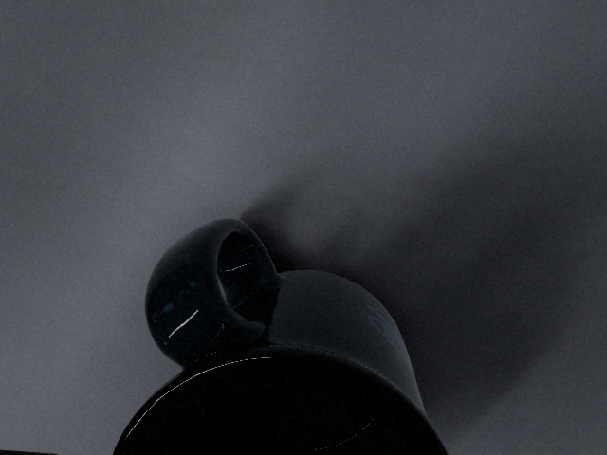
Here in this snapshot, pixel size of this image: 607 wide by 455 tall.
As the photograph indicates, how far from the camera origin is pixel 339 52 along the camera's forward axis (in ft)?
0.623

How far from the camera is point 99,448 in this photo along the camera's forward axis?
0.242 meters

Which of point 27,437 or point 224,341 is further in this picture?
point 27,437

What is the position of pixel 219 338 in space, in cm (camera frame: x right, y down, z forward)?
(-2.5, 3.3, 13.1)

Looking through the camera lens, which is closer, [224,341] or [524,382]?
[224,341]

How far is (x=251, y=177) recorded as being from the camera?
20.5cm

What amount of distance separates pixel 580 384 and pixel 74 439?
261 mm

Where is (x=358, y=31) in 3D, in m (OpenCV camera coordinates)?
(0.023, -0.083, 0.188)

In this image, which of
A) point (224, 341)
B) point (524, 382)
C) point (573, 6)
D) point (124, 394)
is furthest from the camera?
point (124, 394)

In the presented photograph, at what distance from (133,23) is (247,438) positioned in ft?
0.639

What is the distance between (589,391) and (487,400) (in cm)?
4.8

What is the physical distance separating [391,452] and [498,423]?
0.072 metres

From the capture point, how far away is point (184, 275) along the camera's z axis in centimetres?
13.3

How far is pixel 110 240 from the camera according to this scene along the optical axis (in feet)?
0.714

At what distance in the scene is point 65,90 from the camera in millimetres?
205

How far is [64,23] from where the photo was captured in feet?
0.655

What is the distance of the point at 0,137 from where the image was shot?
213mm

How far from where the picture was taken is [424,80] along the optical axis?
0.619ft

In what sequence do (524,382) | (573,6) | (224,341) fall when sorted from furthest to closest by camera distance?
(524,382) > (573,6) > (224,341)

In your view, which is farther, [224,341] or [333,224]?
[333,224]

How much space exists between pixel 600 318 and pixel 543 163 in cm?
7.8

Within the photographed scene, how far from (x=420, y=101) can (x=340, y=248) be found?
0.244 feet

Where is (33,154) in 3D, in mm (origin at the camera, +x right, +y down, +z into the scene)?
(-127, -35, 213)
